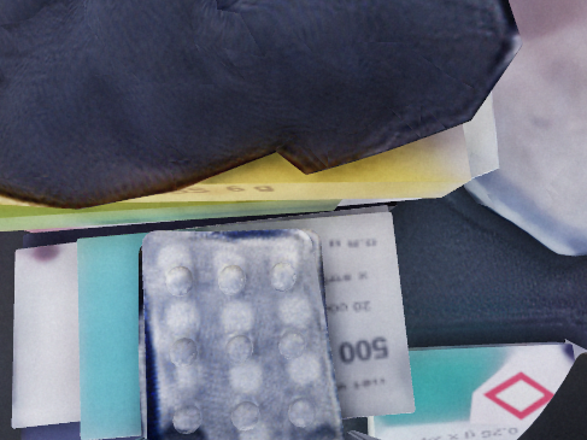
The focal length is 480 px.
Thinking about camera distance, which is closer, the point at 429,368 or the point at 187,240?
the point at 187,240

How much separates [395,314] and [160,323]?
3.12 inches

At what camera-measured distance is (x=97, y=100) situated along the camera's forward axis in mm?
116

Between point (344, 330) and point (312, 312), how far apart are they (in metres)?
0.016

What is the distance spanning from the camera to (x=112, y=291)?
16.1 centimetres

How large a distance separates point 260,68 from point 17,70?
0.068 meters

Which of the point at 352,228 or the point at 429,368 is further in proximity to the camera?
the point at 429,368

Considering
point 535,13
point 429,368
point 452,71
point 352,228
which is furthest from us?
point 429,368

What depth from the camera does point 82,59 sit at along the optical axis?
11.2cm

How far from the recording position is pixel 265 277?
15.8 cm

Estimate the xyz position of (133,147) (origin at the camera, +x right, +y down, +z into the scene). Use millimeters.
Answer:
(-42, -19, 123)

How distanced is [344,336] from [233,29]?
0.110 metres

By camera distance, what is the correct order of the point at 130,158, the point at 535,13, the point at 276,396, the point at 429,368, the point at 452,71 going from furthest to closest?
1. the point at 429,368
2. the point at 535,13
3. the point at 276,396
4. the point at 130,158
5. the point at 452,71

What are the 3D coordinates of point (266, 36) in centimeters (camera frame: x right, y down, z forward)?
(-0.5, -3.4, 9.1)

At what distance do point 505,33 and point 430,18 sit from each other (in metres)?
0.015

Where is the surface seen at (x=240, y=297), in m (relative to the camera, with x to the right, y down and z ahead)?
(-0.017, 0.025, 0.155)

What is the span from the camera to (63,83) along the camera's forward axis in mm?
113

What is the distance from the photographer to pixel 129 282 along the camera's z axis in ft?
0.533

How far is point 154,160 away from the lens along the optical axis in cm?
12.4

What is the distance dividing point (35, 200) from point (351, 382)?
0.114 meters

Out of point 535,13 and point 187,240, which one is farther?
point 535,13

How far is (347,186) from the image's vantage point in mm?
143

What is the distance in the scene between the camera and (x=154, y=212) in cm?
16.2
